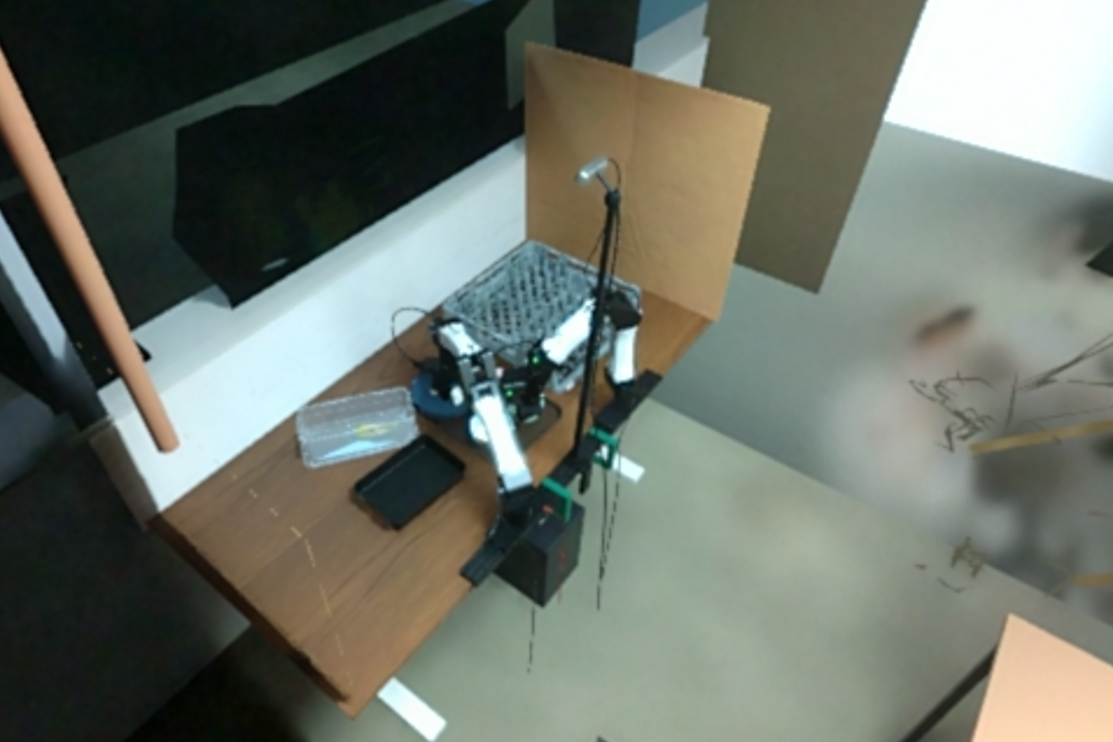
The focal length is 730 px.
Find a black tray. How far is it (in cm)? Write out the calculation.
Location: (425, 470)
Edge pixels: (372, 510), (448, 450)
Size in pixels = √((448 - 372)² + (510 - 450)²) = 97 px
True size ≈ 26.6 cm
Depth = focal length · true size / size in pixels = 730 · 26.6 / 97 = 200.2 cm
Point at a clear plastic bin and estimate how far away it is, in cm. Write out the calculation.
Location: (320, 428)
Edge pixels: (299, 436), (414, 413)
Size in pixels = √((414 - 299)² + (436 - 413)²) = 117 px
True size ≈ 32.9 cm
Depth = focal length · true size / size in pixels = 730 · 32.9 / 117 = 205.3 cm
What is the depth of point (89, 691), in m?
2.031
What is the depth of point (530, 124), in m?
2.489
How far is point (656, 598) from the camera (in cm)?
256.0
